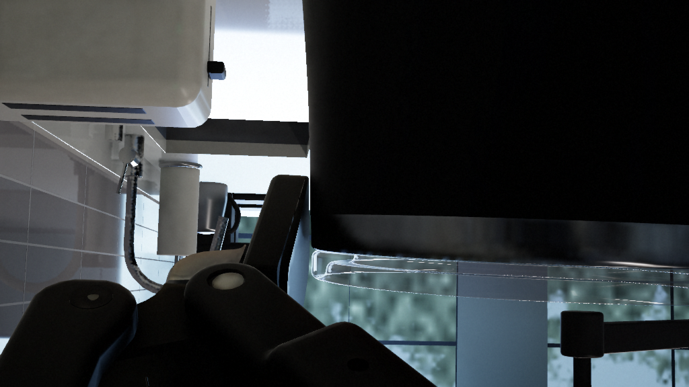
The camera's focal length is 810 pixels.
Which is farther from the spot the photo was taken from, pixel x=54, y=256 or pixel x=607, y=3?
Pixel x=54, y=256.

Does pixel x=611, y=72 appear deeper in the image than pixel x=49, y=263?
No.

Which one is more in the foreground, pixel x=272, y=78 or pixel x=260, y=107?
Pixel x=272, y=78.

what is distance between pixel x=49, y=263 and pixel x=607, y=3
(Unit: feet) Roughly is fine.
5 feet.

